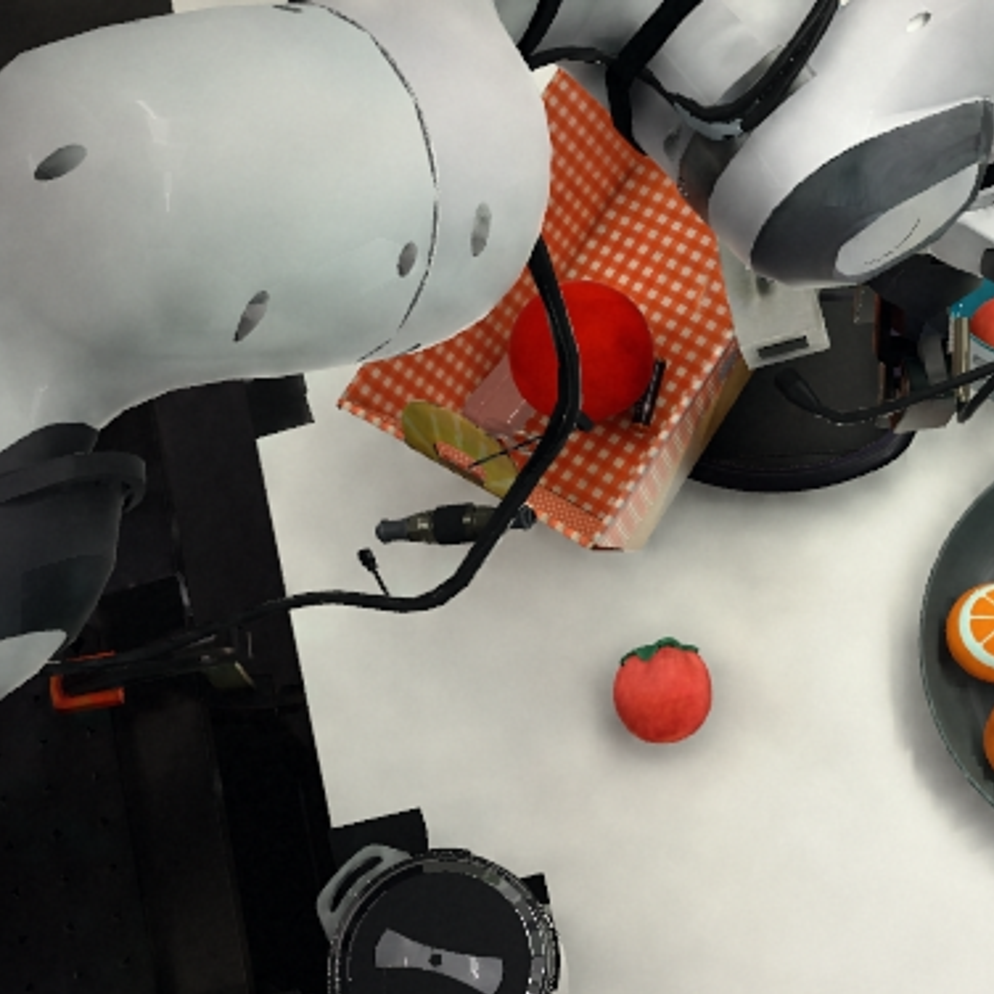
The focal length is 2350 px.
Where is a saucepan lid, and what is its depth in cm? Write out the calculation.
Pixel: (479, 939)
Edge pixels: (331, 954), (554, 954)
Span in pixels = 554 − 331 = 223 px
True span ≈ 11.2 cm
Distance from the camera = focal length × true span ÷ span in pixels = 2350 × 11.2 ÷ 223 = 118.0 cm
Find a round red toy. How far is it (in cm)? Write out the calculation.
Pixel: (659, 709)
Edge pixels: (662, 639), (662, 742)
Span in pixels = 742 − 639 = 103 px
True span ≈ 5.5 cm
Distance from the camera = focal length × true span ÷ span in pixels = 2350 × 5.5 ÷ 103 = 125.5 cm
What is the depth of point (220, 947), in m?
1.225
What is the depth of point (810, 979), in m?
1.240
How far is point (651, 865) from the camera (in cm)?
126.5
